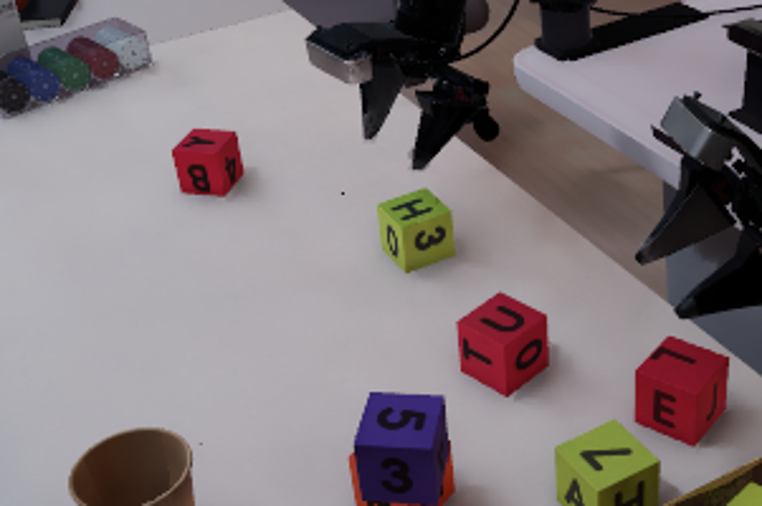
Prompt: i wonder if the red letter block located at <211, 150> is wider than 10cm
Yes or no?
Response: no

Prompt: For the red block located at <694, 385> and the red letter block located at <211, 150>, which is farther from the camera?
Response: red letter block

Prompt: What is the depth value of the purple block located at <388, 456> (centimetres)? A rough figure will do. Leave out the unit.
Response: 71

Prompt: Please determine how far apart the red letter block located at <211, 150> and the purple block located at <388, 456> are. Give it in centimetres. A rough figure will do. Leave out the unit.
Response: 54

